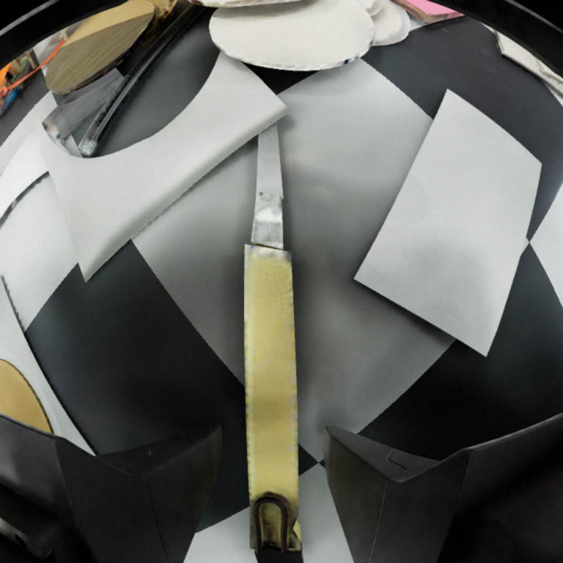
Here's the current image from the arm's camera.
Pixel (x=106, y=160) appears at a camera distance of 0.107 m.
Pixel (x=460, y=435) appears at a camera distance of 0.098 m.
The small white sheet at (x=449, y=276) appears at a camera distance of 0.099 m.
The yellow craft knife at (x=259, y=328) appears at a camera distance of 0.091 m.
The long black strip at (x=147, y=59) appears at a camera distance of 0.105 m.
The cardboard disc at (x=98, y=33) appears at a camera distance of 0.098 m.
